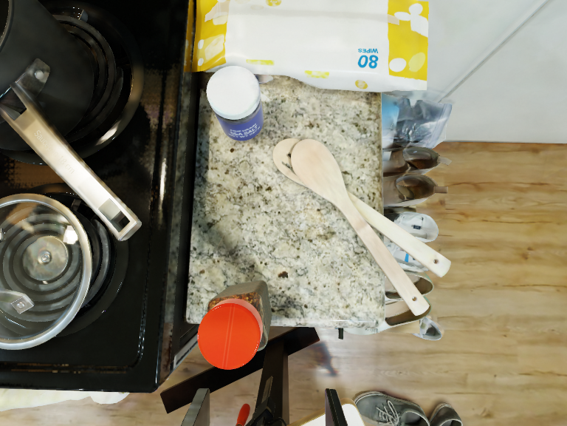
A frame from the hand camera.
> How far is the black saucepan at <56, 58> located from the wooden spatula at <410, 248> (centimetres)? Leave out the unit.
47.9
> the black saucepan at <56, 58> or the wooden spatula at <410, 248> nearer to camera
black saucepan
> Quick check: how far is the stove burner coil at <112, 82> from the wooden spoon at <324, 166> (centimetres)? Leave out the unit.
30.0
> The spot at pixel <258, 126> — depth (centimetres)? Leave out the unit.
38.5
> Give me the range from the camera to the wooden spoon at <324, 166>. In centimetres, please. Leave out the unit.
38.4
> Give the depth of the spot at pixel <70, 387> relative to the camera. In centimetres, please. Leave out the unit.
31.0
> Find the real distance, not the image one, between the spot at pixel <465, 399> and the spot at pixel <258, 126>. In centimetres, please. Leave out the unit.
144.4
